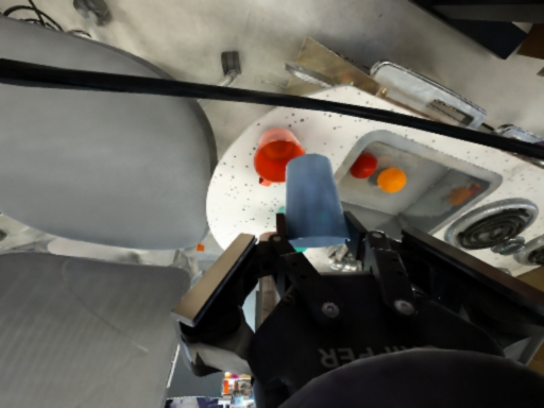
### Between the orange fruit located at (397, 180) and the point at (481, 38), what's closest to the camera? Tell me briefly.
The closer one is the orange fruit located at (397, 180).

### I want the one farther from the camera, the point at (169, 77) or the stove knob located at (515, 247). Tell me briefly.
The stove knob located at (515, 247) is farther.

### Does the orange mug located at (275, 143) sit beyond the 19 cm mark from the camera? Return a boolean.
True

### Less than 20 cm between the lens and the blue cup located at (307, 231)? Return a boolean.
True

### Estimate the distance from the camera to the point at (499, 319). No need to be exact. Tell me briefly.
It's about 7 cm away.

### What's the camera's distance to the point at (307, 347)? No need to be exact. Tell me briefly.
The point at (307, 347) sits about 7 cm away.

